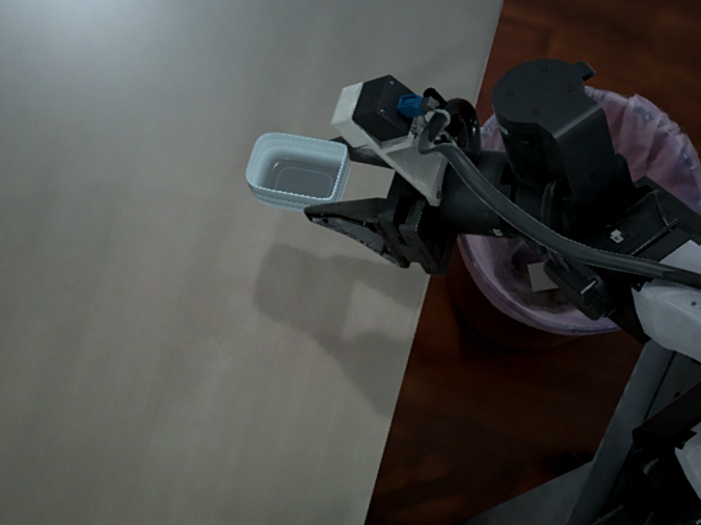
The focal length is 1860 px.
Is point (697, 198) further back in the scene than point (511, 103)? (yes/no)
Yes.
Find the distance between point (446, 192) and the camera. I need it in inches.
Its depth is about 47.7 inches.
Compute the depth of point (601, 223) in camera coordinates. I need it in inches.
It's roughly 46.0 inches from the lens.
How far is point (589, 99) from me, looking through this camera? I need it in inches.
I'd say 44.1 inches.
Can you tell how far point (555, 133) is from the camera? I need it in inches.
Roughly 43.7 inches.
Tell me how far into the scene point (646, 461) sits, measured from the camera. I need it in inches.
49.0 inches or so.
